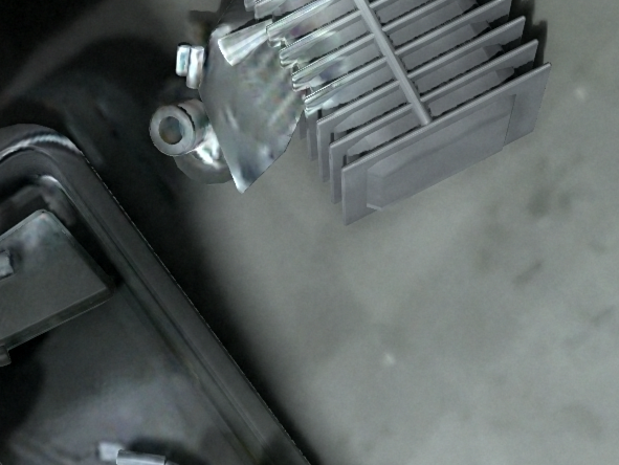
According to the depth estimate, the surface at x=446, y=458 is 1.3 m from the camera.
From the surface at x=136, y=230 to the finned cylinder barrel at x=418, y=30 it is 0.2 m.
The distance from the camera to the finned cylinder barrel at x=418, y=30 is 1.3 m.
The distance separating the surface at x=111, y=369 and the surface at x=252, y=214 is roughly 0.1 m.
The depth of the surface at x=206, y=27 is 1.4 m.
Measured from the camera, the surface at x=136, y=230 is 1.3 m away.
